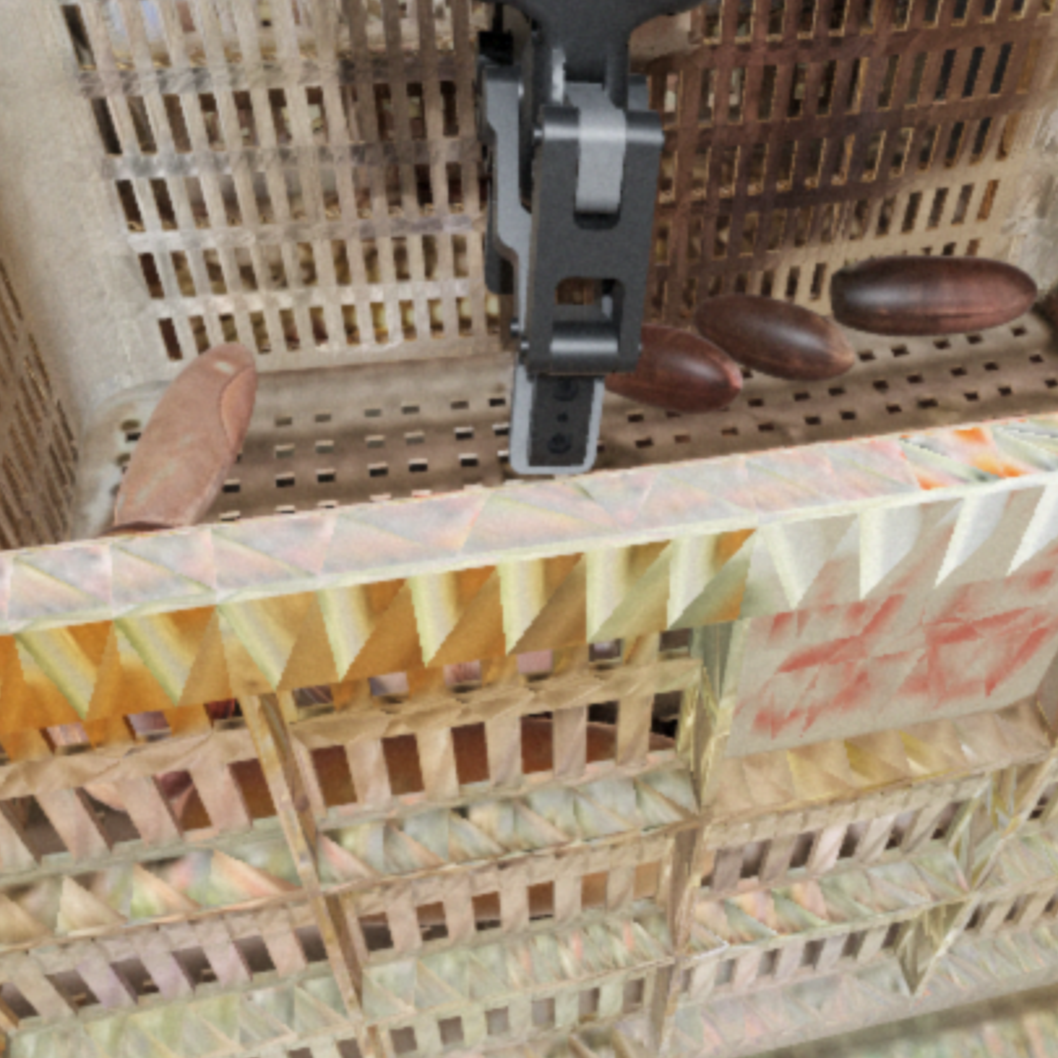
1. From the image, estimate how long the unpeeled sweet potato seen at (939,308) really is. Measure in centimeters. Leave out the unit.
10.6
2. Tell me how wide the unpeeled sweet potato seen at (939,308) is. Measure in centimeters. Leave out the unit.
4.1
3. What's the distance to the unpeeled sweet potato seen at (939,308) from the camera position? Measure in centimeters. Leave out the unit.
60.3
